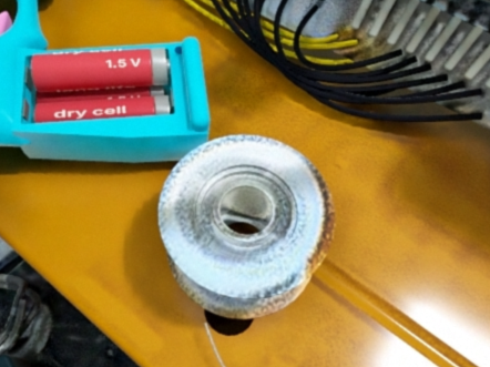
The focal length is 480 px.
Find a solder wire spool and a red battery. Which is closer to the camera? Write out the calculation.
Solder wire spool: at (248, 164), depth ~ 15.7 cm
Red battery: at (136, 69), depth ~ 17.9 cm
Comparison: 15.7 < 17.9
Answer: solder wire spool
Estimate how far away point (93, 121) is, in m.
0.17
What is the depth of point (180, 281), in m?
0.17
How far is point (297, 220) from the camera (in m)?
0.15
